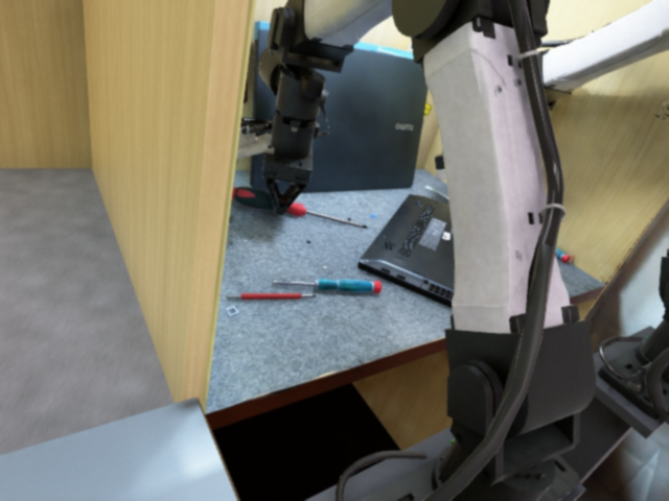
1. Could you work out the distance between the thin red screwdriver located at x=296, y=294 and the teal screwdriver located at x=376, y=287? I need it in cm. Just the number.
10.5
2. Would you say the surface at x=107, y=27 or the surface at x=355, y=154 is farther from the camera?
surface at x=355, y=154
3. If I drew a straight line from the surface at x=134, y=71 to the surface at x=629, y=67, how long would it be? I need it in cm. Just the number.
69.2
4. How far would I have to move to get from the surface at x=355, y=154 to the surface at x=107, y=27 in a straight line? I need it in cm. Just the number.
44.8
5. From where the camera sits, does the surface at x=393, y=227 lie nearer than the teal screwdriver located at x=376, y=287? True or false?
false
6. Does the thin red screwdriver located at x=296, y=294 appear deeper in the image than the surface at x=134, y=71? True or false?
true
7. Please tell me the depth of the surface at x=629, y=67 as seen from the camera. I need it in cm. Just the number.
64.8
